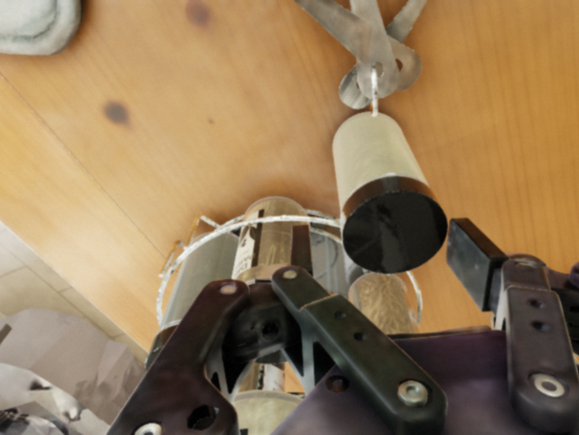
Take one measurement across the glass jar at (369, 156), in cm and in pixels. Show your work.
Physical size: about 4.0 cm
Edge pixels: (334, 166), (409, 146)
Size in pixels = sqrt((409 - 334)^2 + (166 - 146)^2) = 78 px
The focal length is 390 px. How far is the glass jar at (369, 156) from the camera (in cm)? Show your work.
Distance from the camera = focal length * physical size / size in pixels = 390 * 4.0 / 78 = 20.0 cm
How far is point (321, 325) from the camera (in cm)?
9.2
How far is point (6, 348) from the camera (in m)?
1.420
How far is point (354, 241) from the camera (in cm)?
16.8
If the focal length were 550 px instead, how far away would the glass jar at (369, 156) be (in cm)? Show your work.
Distance from the camera = focal length * physical size / size in pixels = 550 * 4.0 / 78 = 28.2 cm
